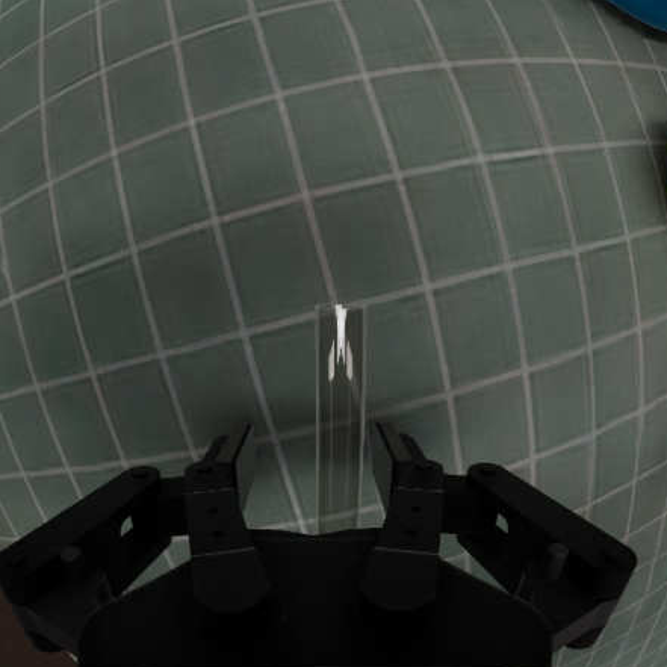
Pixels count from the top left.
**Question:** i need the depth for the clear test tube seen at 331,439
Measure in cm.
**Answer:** 14.5 cm

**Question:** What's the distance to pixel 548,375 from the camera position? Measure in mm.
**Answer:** 165 mm

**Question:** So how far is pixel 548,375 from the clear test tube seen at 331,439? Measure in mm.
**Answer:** 104 mm

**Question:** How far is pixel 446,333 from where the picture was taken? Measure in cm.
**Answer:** 16.0 cm

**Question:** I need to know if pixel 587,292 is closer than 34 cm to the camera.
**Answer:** yes

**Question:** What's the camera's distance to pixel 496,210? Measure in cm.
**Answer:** 15.3 cm

